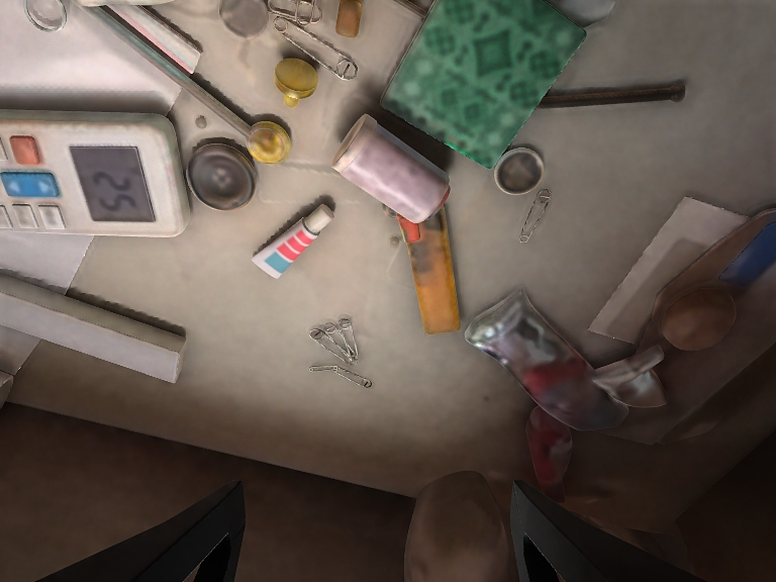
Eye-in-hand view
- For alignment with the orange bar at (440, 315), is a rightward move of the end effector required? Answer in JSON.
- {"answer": true}
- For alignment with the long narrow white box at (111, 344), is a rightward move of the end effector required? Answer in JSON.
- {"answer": false}
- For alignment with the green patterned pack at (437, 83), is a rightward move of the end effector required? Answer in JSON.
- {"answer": true}
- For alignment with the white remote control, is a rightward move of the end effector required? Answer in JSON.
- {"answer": false}
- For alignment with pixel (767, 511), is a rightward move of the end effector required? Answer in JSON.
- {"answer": true}
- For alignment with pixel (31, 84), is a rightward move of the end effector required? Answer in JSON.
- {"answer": false}
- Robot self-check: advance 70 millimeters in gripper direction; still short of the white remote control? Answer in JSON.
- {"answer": true}
